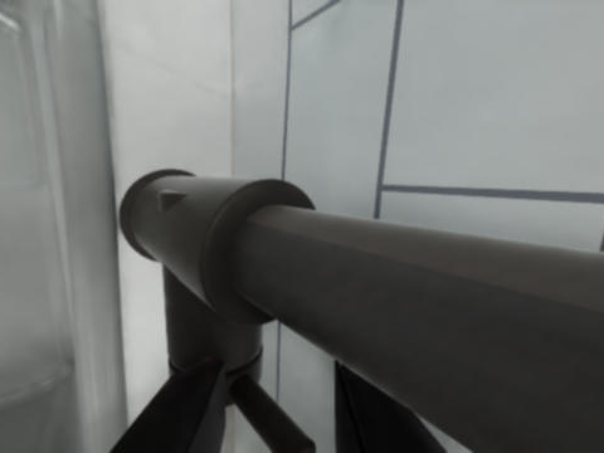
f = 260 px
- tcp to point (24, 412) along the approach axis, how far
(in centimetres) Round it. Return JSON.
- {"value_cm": 5}
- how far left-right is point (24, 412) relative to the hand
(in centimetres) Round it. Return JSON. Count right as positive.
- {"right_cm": -12}
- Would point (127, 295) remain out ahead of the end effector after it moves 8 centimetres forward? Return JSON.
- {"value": false}
